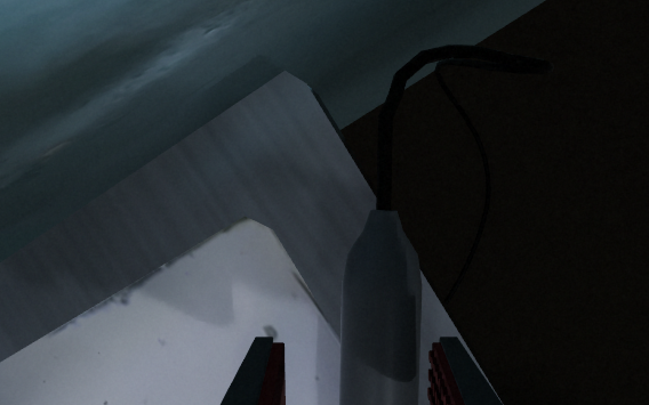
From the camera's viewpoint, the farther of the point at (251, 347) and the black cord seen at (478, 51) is the black cord seen at (478, 51).
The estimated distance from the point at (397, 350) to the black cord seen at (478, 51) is 10.5 centimeters.
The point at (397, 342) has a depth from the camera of 17.9 centimeters.
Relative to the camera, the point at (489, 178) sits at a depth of 56.7 centimeters.
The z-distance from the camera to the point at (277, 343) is 16.2 centimeters.
